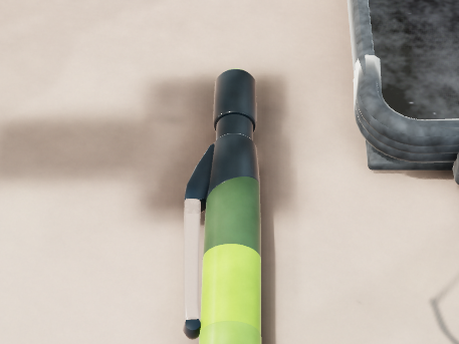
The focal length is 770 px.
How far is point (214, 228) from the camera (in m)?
0.15
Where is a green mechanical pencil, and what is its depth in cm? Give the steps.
Location: (236, 229)
Edges: (183, 269), (261, 268)
Span in the image = sqrt((261 - 183)^2 + (269 - 268)^2) = 78 px
Actual span ≈ 1.5 cm
Distance = focal length * actual span / span in the image = 770 * 1.5 / 78 = 14.8 cm
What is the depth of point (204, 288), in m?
0.14
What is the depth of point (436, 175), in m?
0.17
